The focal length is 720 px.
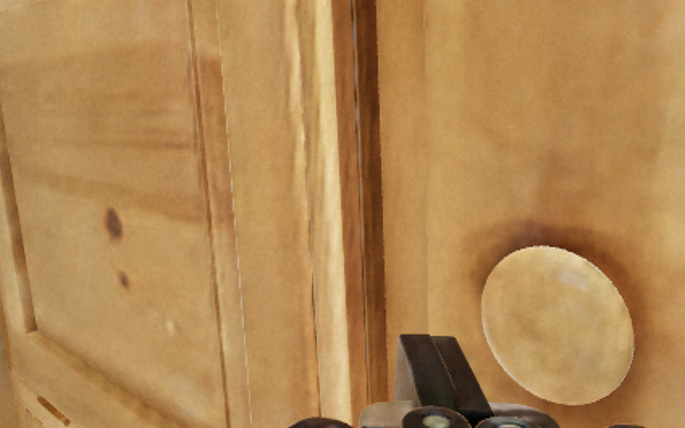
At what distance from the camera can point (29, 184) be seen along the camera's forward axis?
509 millimetres

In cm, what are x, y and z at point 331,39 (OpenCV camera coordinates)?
(-0.4, -5.9, 24.9)

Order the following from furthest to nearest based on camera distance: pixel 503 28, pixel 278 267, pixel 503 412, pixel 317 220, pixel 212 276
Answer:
1. pixel 212 276
2. pixel 278 267
3. pixel 317 220
4. pixel 503 28
5. pixel 503 412

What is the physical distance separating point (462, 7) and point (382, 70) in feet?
0.13

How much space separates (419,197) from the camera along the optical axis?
241 millimetres

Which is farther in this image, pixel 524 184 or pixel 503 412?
pixel 524 184

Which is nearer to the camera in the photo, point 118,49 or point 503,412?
point 503,412

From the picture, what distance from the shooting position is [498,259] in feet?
0.72

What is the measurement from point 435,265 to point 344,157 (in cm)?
5.2

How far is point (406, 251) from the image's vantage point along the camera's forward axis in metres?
0.25

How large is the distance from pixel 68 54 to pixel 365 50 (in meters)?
0.24

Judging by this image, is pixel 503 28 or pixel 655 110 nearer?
pixel 655 110

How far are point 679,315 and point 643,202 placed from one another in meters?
0.03

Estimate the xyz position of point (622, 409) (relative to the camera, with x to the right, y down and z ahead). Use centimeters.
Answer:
(7.5, 5.3, 20.1)

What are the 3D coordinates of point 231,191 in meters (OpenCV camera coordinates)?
(-0.051, -0.010, 0.332)

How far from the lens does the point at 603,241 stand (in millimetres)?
196

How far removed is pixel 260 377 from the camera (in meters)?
0.33

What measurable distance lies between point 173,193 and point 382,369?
0.14 meters

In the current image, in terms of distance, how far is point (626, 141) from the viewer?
0.19 m

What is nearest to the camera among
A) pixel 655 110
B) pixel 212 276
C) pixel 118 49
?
pixel 655 110

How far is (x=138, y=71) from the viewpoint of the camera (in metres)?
0.36

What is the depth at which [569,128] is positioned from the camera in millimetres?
197

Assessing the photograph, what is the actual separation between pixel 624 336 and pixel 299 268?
143mm
